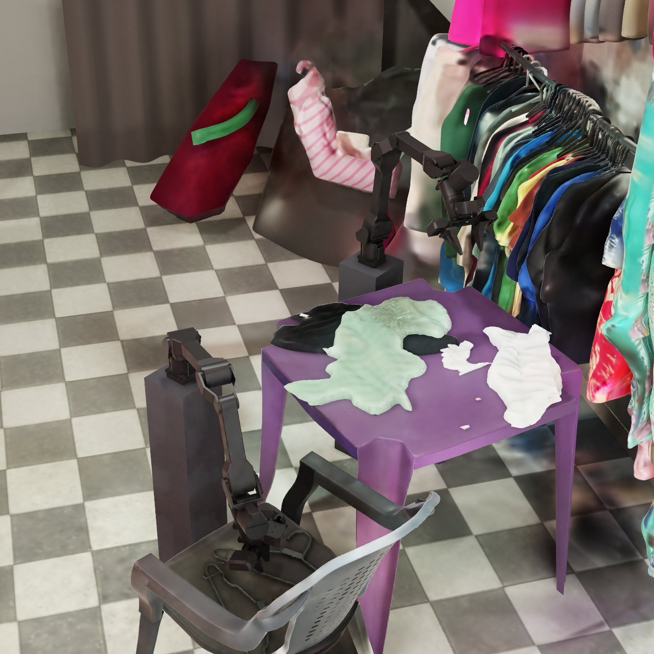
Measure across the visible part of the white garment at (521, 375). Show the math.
Real span ≈ 18.6 cm
Edges: (487, 378), (560, 373)
Apparent span = √((560 - 487)² + (378 - 373)²) = 73 px
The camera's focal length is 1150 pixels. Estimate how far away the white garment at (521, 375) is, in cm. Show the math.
Depth = focal length · real span / apparent span = 1150 · 18.6 / 73 = 293.0 cm
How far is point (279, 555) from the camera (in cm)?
282.5
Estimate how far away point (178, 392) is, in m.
2.903
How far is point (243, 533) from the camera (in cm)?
267.1
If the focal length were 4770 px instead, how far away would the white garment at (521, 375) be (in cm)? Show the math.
Depth = focal length · real span / apparent span = 4770 · 18.6 / 73 = 1215.4 cm
